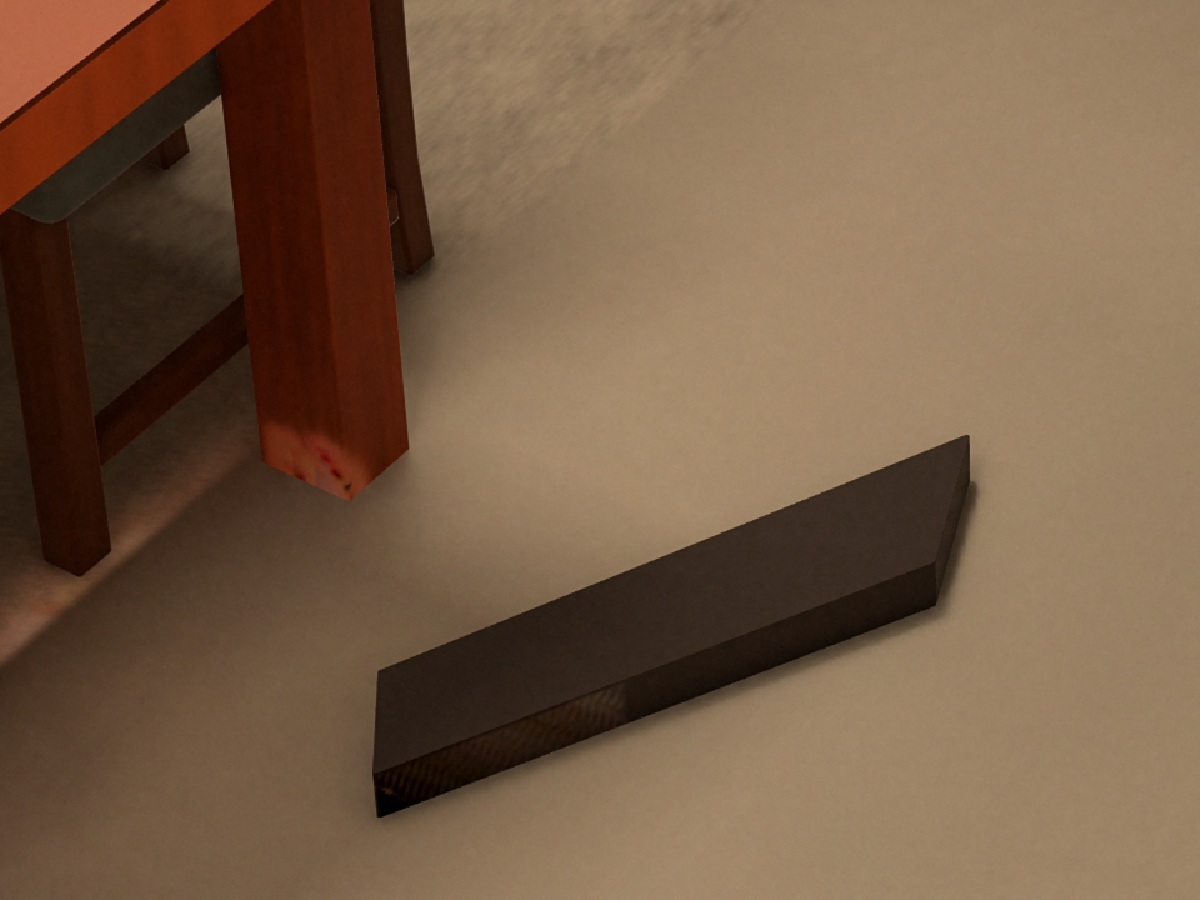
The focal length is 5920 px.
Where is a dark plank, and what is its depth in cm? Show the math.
Pixel: (863, 565)
Endpoints: (373, 751), (959, 516)
Span in the image = sqrt((959 - 373)^2 + (751 - 516)^2) = 631 px
Real span: about 44.5 cm
Distance = focal length * real span / span in the image = 5920 * 44.5 / 631 = 417.5 cm
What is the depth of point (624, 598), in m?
3.97
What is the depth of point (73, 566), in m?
4.09
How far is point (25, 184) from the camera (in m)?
3.42
